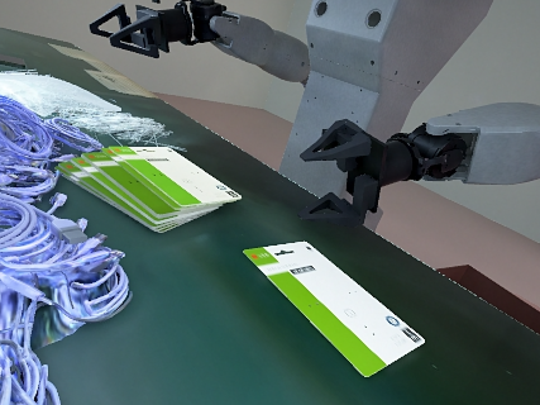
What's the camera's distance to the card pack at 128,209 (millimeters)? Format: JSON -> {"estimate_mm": 401}
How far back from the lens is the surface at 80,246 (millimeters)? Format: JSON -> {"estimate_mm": 276}
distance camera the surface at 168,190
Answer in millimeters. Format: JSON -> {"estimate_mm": 443}
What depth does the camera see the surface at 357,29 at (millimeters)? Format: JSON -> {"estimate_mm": 631}
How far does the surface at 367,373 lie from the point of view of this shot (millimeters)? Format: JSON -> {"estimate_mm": 290}
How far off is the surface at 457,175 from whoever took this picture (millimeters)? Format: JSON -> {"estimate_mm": 534}
